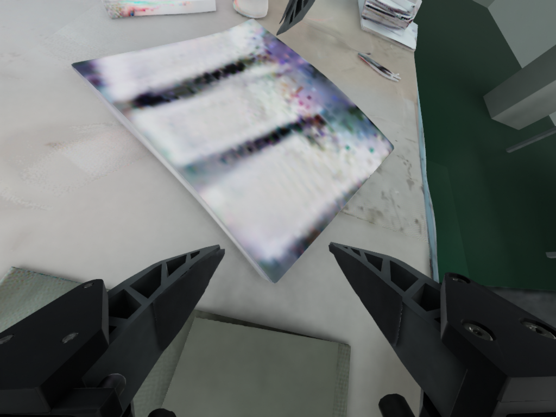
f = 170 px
(1) what is distance of the spot at (x=374, y=396) to the camera
(in mm) Digits only.
Solution: 167
(2) How far off is the spot at (x=196, y=55) from whoever took this picture (mm)? Digits only.
Solution: 200
(3) How far does the spot at (x=279, y=140) sit from the spot at (x=388, y=371) (mm)? Digits only.
Solution: 272
(4) How far off is the spot at (x=388, y=371) from whoever took this picture (mm)? Digits only.
Solution: 177
(5) Which sits closer to the camera, the spot at (x=279, y=140) or the spot at (x=420, y=150), in this frame?
Solution: spot at (x=279, y=140)
